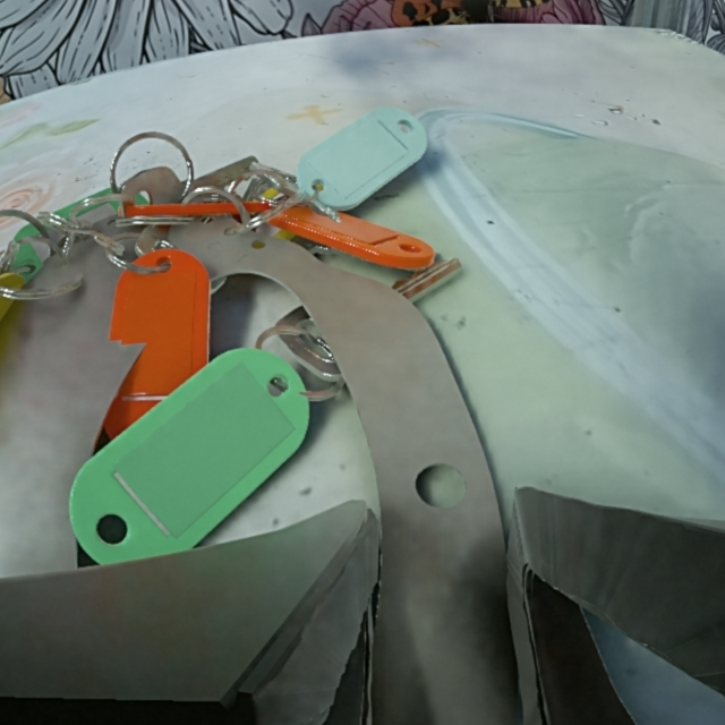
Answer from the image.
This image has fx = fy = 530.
Does the silver metal key holder seen at (5, 485) appear closer to the camera than the surface at (536, 61) in this picture? Write 1 for yes and 0 for no.
Answer: 1
Which of the surface at (719, 478) and the surface at (20, 125) is at the greater distance from the camera? Tell me briefly.
Answer: Looks like the surface at (20, 125).
Depth of the surface at (284, 299) from the viewer? Tell me briefly.
Answer: Close to 128 mm.
